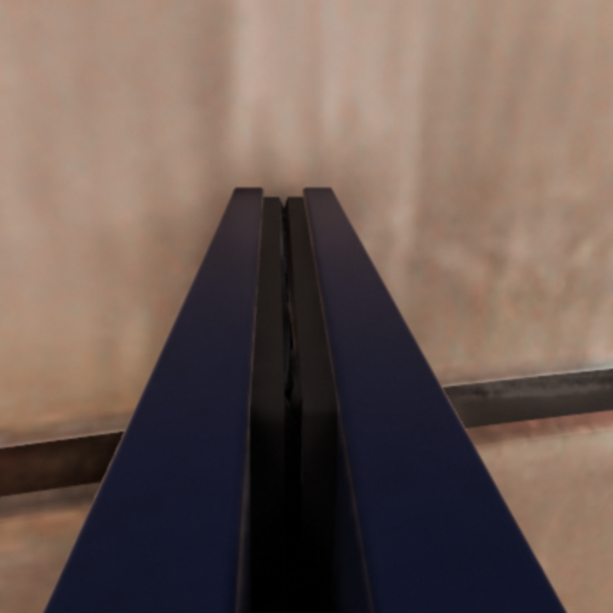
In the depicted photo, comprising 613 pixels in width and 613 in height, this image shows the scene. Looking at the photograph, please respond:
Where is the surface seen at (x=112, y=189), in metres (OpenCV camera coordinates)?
(-0.023, -0.014, 0.079)

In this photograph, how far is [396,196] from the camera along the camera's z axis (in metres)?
0.09

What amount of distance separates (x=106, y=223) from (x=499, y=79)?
55 mm

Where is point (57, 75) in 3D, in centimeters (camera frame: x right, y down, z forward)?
(-2.7, -2.5, 7.1)

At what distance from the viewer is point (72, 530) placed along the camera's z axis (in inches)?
3.21

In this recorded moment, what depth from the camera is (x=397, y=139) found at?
9.0 cm

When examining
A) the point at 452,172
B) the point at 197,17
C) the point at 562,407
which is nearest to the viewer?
the point at 197,17

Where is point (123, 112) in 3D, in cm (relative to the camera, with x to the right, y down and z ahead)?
(-2.1, -2.2, 7.6)

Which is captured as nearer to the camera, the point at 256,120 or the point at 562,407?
the point at 256,120

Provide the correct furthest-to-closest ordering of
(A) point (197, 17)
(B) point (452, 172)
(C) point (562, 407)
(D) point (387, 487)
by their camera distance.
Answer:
(C) point (562, 407) → (B) point (452, 172) → (A) point (197, 17) → (D) point (387, 487)

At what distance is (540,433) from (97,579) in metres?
0.09

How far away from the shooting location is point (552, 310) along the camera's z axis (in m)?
0.11

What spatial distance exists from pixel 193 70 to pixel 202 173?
1.2 cm

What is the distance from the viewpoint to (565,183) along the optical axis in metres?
0.10

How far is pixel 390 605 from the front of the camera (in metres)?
0.03

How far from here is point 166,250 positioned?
8.5cm

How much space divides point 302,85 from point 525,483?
66 millimetres

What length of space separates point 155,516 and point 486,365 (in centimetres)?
9.2

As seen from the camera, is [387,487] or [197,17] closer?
[387,487]

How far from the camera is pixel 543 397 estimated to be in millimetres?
326

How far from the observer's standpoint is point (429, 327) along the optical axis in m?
0.11

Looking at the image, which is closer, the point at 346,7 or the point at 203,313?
the point at 203,313
